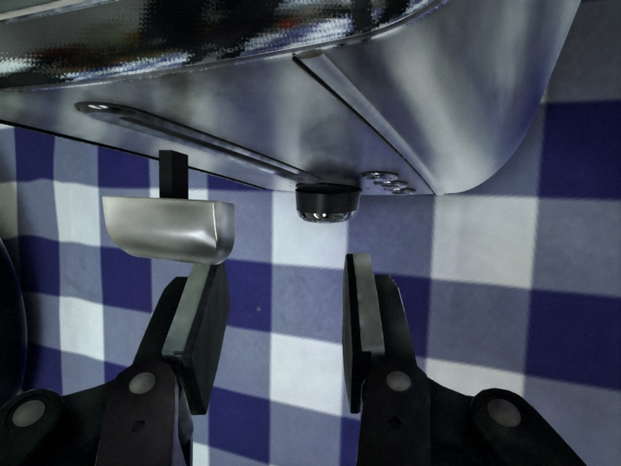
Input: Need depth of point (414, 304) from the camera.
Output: 8.2 inches
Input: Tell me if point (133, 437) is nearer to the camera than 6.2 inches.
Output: yes
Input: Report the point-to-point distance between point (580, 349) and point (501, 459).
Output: 5.6 inches
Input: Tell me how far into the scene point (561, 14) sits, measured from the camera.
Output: 2.5 inches
